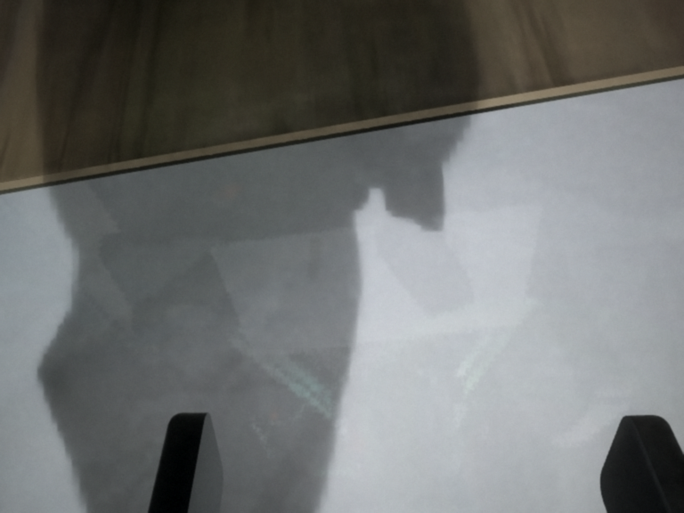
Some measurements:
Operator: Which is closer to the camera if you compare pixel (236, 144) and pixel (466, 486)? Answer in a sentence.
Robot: Of pixel (236, 144) and pixel (466, 486), the shallower in depth is pixel (466, 486).
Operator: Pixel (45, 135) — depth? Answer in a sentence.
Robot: As far as I can tell, pixel (45, 135) is 427 mm from the camera.
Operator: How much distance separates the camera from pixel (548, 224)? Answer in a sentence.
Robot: In this image, the depth of pixel (548, 224) is roughly 331 mm.
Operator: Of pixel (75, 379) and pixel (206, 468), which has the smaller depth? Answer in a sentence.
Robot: Of pixel (75, 379) and pixel (206, 468), nearest the camera position is pixel (206, 468).
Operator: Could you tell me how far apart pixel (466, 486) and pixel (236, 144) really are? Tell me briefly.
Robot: Pixel (466, 486) and pixel (236, 144) are 227 mm apart.
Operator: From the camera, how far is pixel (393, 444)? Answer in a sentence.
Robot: The estimated depth of pixel (393, 444) from the camera is 281 mm.
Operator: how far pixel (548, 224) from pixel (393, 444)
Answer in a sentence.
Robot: The direct distance between pixel (548, 224) and pixel (393, 444) works out to 131 mm.
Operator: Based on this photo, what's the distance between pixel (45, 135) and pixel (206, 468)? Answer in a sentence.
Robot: Measured point to point, pixel (45, 135) and pixel (206, 468) are 369 mm apart.
